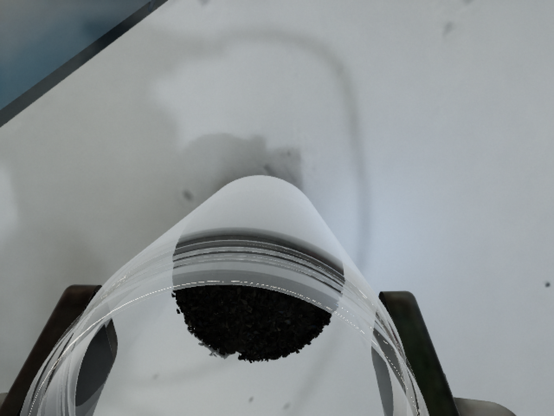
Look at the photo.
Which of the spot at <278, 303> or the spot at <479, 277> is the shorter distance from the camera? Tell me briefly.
The spot at <278, 303>, by the look of it.
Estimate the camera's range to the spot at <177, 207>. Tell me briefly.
I'd estimate 260 mm.
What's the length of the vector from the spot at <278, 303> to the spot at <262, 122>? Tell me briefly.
Just about 120 mm.
